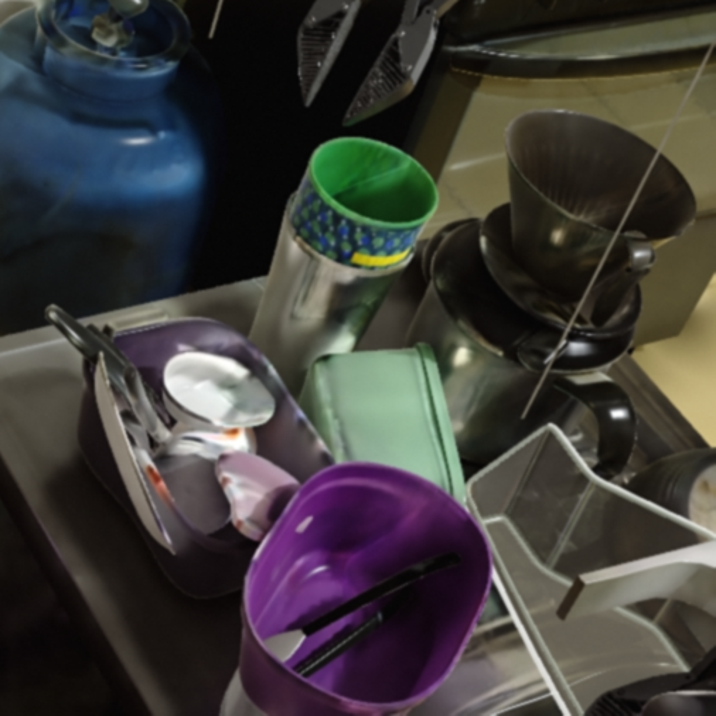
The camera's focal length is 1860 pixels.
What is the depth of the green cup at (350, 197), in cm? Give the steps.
Physical span ≈ 9.1 cm
Edge pixels: (304, 174), (421, 233)
Apparent span = √((421 − 304)² + (233 − 174)²) = 131 px
Depth = focal length × physical span / apparent span = 1860 × 9.1 / 131 = 129.2 cm
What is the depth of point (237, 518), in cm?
117.7
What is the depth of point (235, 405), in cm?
130.5
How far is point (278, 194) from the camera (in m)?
2.339
